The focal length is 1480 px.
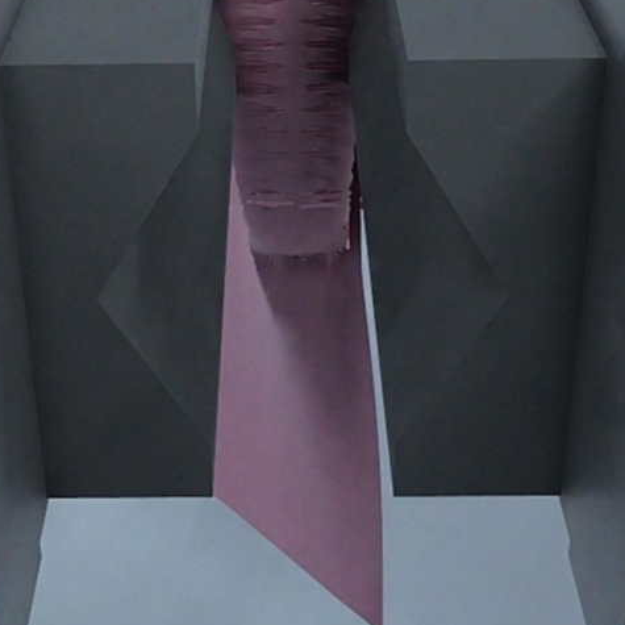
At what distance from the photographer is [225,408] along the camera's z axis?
16.3cm

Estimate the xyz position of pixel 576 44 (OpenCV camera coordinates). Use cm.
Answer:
(1.0, -1.0, 5.7)

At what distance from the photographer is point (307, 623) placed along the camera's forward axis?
29.1cm

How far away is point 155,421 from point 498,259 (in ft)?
0.054

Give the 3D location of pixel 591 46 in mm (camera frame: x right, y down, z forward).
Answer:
(11, -10, 57)

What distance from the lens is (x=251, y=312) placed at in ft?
0.477

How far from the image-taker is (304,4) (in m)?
0.101

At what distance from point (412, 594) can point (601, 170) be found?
0.243m

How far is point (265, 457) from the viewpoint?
5.88 inches

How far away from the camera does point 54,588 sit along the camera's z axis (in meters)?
0.286

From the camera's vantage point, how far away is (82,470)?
0.216 feet

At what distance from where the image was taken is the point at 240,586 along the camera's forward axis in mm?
289

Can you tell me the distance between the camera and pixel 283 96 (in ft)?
0.337

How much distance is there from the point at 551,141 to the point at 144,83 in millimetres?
16

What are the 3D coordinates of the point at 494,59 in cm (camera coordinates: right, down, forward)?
(0.7, -1.0, 5.6)
